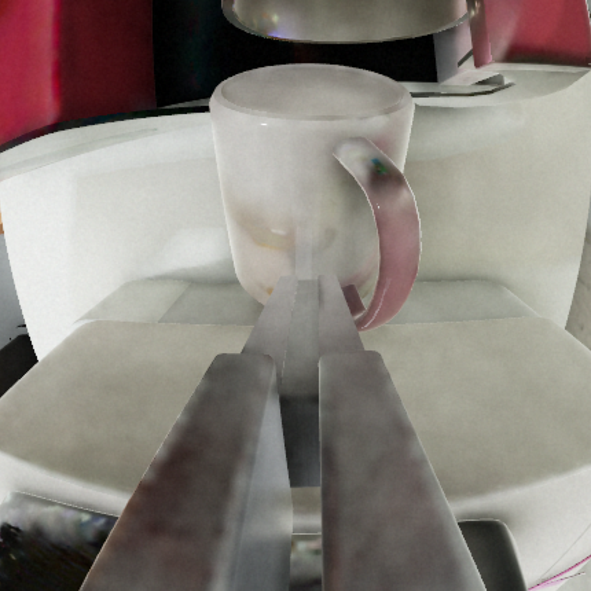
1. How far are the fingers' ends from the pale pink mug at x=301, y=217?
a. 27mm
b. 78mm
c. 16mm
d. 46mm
d
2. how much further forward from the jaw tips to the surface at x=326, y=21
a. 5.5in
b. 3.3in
b
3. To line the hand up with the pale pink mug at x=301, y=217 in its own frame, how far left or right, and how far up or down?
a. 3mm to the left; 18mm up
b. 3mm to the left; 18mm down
a
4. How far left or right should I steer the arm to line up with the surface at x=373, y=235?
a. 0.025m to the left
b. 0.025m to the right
b
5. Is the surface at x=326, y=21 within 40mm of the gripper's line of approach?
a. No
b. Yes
a
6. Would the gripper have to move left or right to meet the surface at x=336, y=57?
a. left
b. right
b
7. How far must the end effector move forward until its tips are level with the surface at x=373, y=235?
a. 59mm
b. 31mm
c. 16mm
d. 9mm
a
